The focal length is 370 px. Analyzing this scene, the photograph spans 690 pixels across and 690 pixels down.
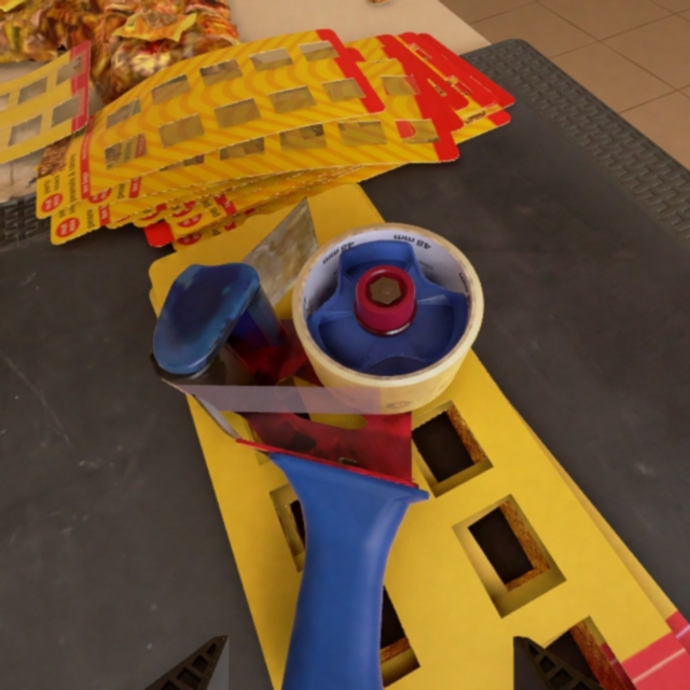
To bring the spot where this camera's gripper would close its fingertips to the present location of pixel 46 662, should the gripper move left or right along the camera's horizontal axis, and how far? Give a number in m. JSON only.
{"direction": "left", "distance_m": 0.160}

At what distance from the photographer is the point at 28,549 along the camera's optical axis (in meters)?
0.213

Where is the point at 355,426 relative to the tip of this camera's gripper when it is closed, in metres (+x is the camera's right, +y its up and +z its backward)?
(-0.002, 0.056, -0.078)

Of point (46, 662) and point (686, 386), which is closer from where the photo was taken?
point (46, 662)

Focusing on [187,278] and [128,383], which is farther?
[128,383]

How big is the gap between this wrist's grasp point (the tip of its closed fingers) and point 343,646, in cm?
1.2

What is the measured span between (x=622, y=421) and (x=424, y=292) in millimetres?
153

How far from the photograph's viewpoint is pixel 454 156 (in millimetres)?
328

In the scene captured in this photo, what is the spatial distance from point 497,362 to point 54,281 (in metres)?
0.347

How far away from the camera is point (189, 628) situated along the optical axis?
192mm

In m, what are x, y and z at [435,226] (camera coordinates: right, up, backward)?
(0.073, 0.096, -0.301)

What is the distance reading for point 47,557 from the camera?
0.211m

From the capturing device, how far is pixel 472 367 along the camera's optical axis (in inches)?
8.34

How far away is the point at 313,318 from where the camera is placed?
0.593 feet

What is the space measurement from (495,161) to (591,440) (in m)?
0.247

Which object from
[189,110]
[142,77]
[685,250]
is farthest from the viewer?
[142,77]

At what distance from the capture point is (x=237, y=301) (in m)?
0.166

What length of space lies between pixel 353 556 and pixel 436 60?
0.474m

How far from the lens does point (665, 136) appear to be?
1.411 meters

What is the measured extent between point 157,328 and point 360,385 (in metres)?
0.093

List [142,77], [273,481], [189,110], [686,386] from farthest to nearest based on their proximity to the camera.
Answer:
[142,77] > [189,110] > [686,386] > [273,481]

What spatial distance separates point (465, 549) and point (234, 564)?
124 mm

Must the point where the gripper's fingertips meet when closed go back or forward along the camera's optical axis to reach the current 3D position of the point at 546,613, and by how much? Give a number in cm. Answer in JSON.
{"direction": "forward", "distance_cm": 3.6}

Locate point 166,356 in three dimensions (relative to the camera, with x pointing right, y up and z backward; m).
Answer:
(-0.076, -0.005, -0.158)

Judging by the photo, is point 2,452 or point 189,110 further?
point 189,110

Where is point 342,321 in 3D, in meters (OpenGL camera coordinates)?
(-0.001, 0.012, -0.185)

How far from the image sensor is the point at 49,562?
0.210 metres
